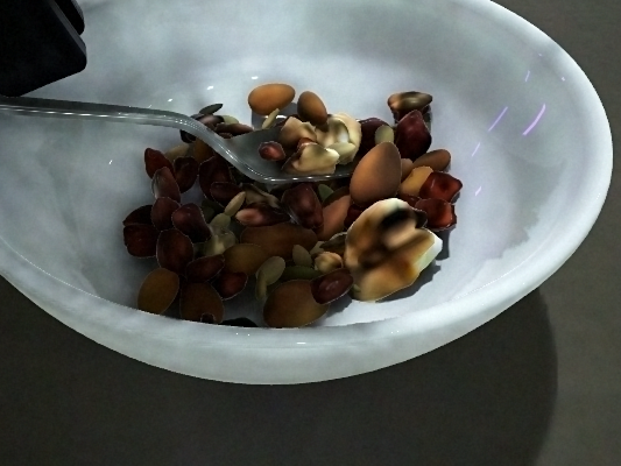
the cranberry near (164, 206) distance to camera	5.6 inches
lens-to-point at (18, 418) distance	5.0 inches
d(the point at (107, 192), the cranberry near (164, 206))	1.2 inches
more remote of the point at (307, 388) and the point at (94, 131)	the point at (94, 131)
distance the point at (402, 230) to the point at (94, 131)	4.5 inches
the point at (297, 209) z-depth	5.8 inches
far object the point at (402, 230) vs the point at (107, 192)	the point at (107, 192)
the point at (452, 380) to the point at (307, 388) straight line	1.7 inches
